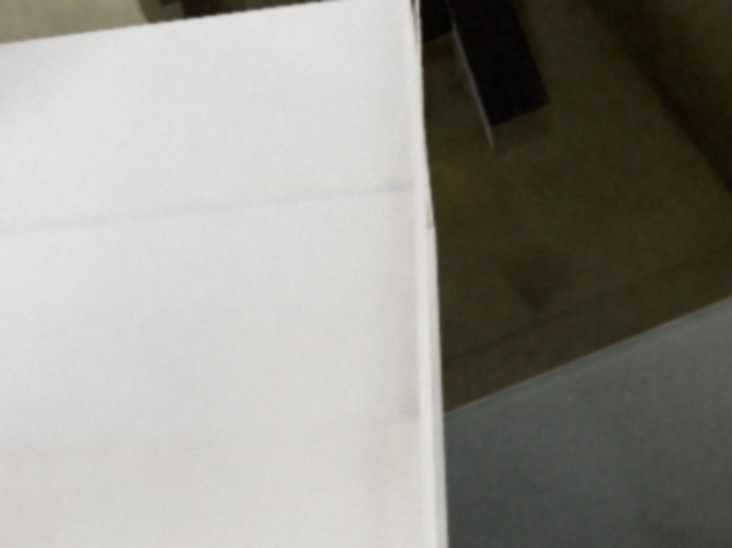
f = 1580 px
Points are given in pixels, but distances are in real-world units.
- dist the point at [459, 200] to the point at [402, 56]: 44.7 inches
- distance from the point at [406, 196] to the point at [210, 40]: 2.5 inches
- depth order the point at [402, 56] vs the point at [459, 200] - farther: the point at [459, 200]
- range the point at [487, 82] to the point at [588, 501]: 19.7 inches
- depth reading for the point at [628, 131]: 58.6 inches
- the point at [210, 40] depth (from camera): 13.7 inches
